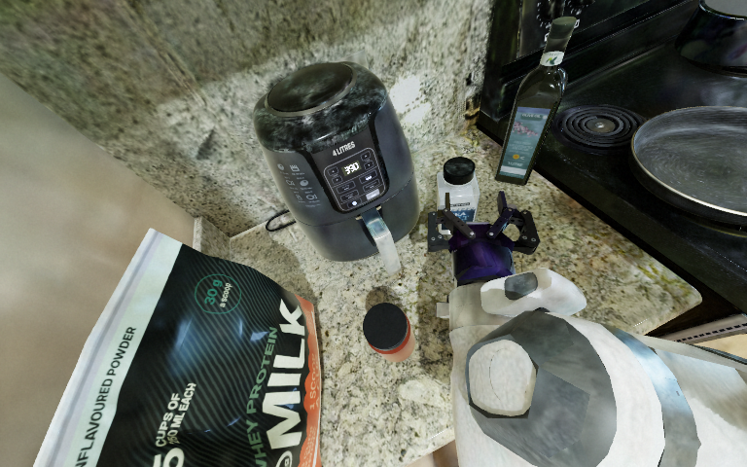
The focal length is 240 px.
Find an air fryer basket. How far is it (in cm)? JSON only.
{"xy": [377, 235], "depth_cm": 39.6}
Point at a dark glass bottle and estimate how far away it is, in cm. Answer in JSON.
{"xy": [545, 90], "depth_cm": 41.6}
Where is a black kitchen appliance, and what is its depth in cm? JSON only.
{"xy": [335, 120], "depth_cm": 32.0}
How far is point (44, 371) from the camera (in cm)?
25.1
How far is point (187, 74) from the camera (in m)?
0.414
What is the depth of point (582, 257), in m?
0.467
